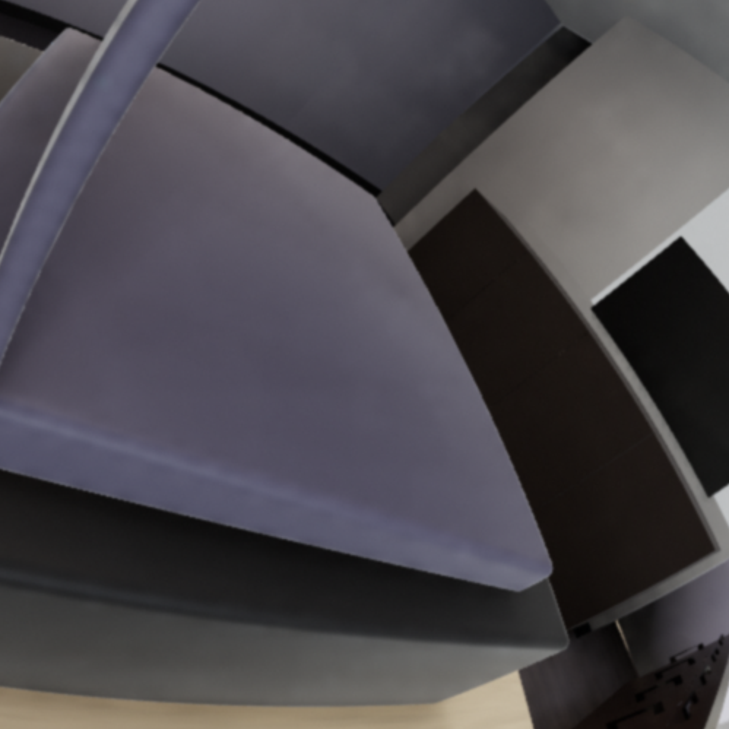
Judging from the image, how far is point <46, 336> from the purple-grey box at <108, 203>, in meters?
It's about 0.086 m.
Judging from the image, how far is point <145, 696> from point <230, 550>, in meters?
It's about 0.104 m.
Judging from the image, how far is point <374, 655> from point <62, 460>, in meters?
It's about 0.157 m.
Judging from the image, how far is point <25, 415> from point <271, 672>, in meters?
It's about 0.155 m.
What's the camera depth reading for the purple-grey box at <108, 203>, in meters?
About 0.199 m.
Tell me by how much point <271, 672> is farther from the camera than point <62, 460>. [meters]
About 0.082 m.
